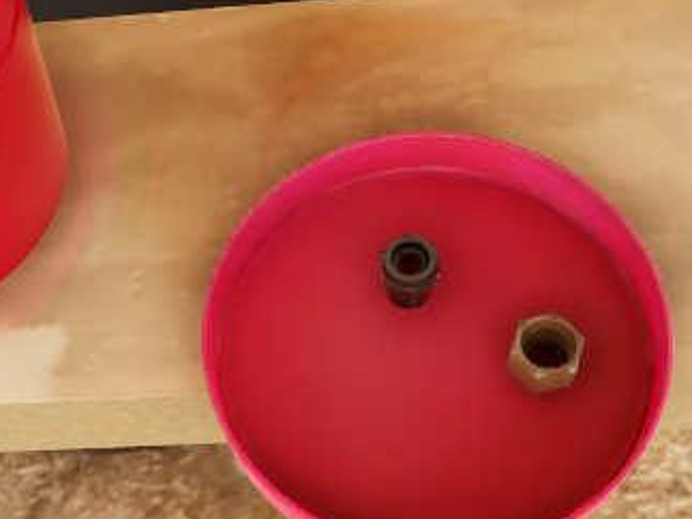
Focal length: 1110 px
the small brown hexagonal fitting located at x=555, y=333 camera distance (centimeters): 29.5
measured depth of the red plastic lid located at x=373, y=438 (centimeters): 28.9
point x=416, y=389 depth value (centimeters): 29.6
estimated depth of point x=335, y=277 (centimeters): 31.2
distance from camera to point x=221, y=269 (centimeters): 29.8
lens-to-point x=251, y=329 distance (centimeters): 30.5
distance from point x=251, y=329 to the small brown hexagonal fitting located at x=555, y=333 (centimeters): 8.1
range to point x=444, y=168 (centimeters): 32.8
